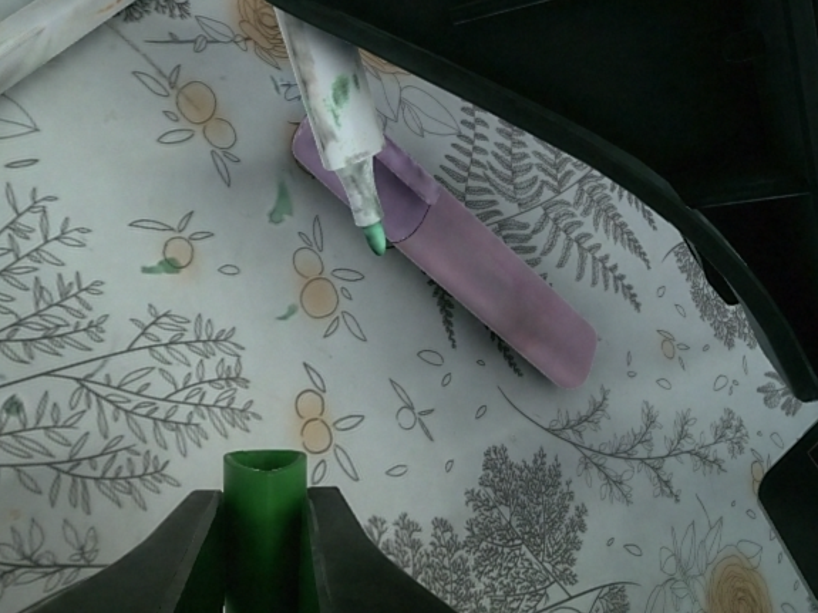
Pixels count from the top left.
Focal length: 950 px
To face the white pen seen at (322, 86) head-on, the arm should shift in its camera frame up.
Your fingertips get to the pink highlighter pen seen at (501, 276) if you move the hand 6.4 centimeters to the right, 4.1 centimeters up and 13.1 centimeters forward.
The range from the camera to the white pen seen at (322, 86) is 17.0 centimeters.
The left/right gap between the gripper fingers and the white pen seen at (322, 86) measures 0.9 centimeters to the right.
